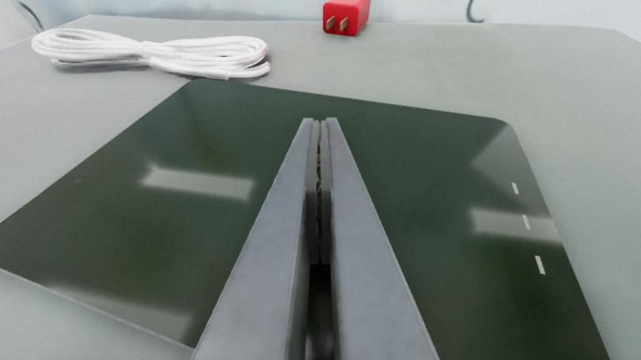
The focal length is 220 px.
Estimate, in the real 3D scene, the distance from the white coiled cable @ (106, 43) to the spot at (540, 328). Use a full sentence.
The real-world distance between the white coiled cable @ (106, 43) and the spot at (540, 328) is approximately 297mm.

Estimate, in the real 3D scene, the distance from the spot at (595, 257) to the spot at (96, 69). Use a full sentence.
The real-world distance between the spot at (595, 257) and the spot at (96, 69) is approximately 327mm.

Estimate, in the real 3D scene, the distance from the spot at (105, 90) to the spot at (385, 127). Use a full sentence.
The real-world distance between the spot at (105, 90) and the spot at (385, 127) is approximately 201mm.

